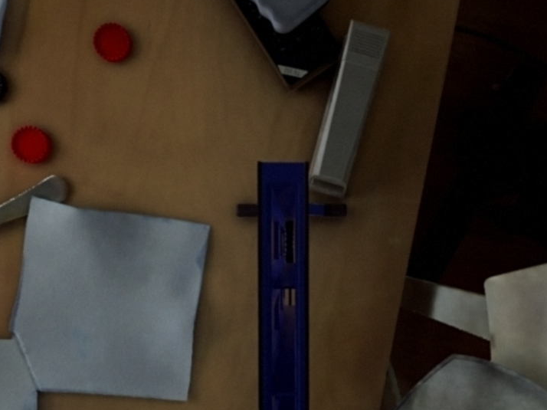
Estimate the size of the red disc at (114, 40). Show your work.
Real size ≈ 3.2 cm
Edge pixels: (97, 52), (127, 32)
Size in pixels = sqrt((127 - 97)^2 + (52 - 32)^2) = 36 px
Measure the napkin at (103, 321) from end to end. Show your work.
Real size ≈ 16.5 cm
Edge pixels: (92, 393), (122, 212)
Size in pixels = sqrt((122 - 92)^2 + (393 - 212)^2) = 183 px
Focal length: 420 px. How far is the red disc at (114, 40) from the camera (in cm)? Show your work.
Distance from the camera = focal length * real size / size in pixels = 420 * 3.2 / 36 = 37.3 cm
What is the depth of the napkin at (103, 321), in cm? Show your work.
Distance from the camera = focal length * real size / size in pixels = 420 * 16.5 / 183 = 37.9 cm
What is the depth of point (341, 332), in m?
0.386
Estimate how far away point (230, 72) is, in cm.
37.6
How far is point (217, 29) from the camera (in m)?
0.374
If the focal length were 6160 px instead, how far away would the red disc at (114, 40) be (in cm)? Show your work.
Distance from the camera = focal length * real size / size in pixels = 6160 * 3.2 / 36 = 547.6 cm
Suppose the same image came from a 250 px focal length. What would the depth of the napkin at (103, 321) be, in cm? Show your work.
Distance from the camera = focal length * real size / size in pixels = 250 * 16.5 / 183 = 22.5 cm
